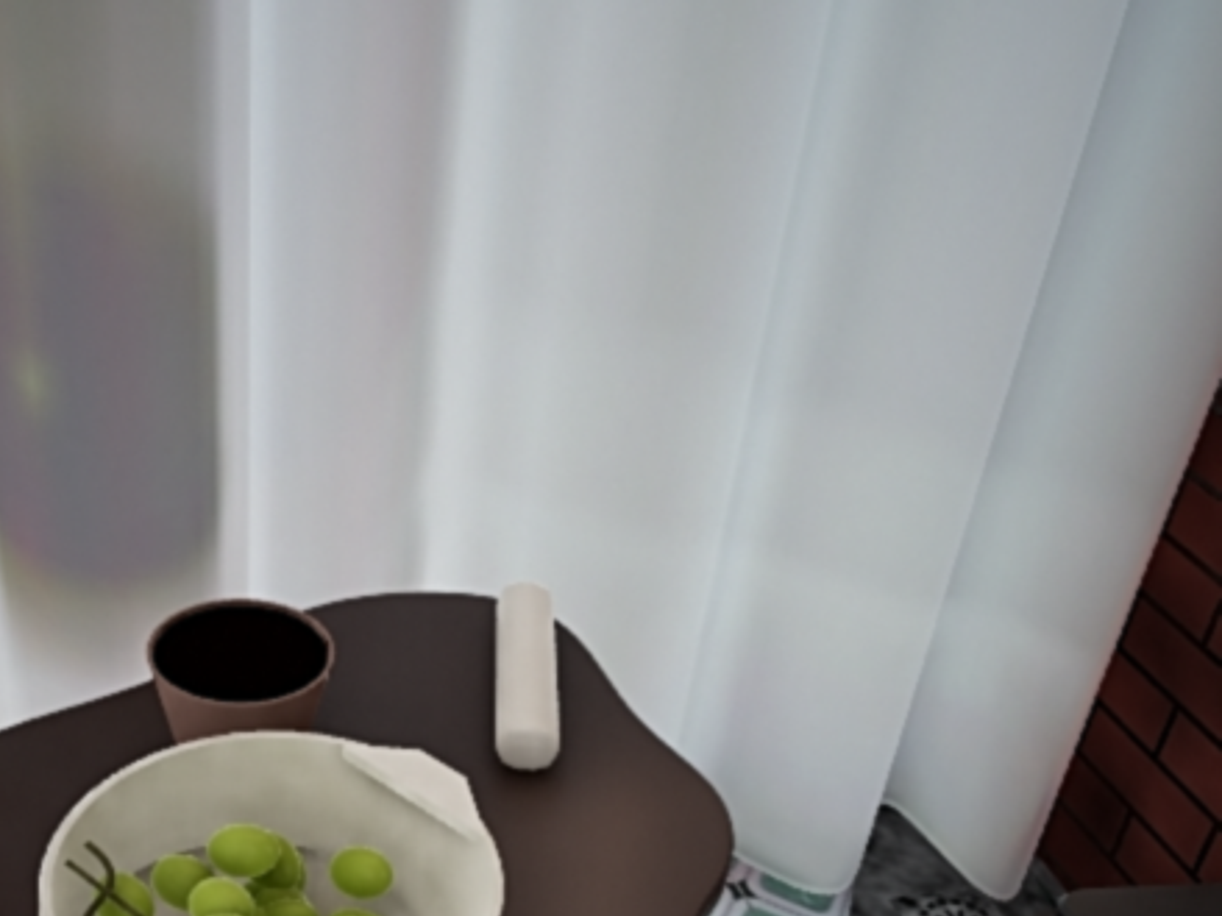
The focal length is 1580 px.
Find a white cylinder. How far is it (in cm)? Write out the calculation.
Location: (533, 677)
Edges: (496, 676), (556, 676)
Size in the image = 556 - 496 = 60 px
Real size ≈ 3.0 cm
Distance = focal length · real size / size in the image = 1580 · 3.0 / 60 = 79.0 cm
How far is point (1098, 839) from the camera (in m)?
1.642
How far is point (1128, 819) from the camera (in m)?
1.596
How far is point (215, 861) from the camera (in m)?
0.606
